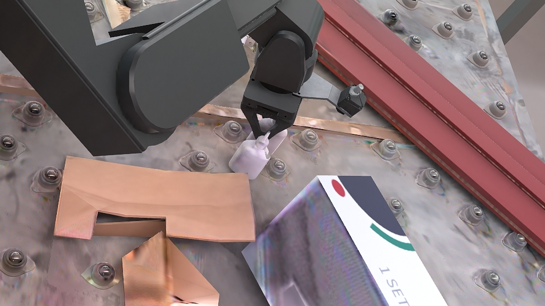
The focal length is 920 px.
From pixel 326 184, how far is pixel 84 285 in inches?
11.21

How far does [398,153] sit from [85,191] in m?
0.476

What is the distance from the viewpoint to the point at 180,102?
821 mm

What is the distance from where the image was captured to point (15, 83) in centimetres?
108.9

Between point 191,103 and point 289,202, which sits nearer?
point 191,103

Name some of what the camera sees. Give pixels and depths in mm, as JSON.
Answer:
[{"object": "white glue bottle", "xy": [254, 155], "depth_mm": 1138}]

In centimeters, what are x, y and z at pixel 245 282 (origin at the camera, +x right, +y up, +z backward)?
(-3.2, -15.3, -109.2)

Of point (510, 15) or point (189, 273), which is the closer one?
point (189, 273)

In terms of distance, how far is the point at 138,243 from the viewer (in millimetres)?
1061

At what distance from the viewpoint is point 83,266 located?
1.016 metres

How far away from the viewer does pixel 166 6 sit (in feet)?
2.965

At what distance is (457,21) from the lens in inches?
60.64

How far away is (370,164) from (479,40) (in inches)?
15.21

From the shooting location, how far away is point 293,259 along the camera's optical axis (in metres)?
1.028

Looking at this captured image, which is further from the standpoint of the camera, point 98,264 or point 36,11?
point 98,264

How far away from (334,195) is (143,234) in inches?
8.97

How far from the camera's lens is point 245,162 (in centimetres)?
115.1

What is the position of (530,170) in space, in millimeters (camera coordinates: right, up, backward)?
(379, -25, -1357)
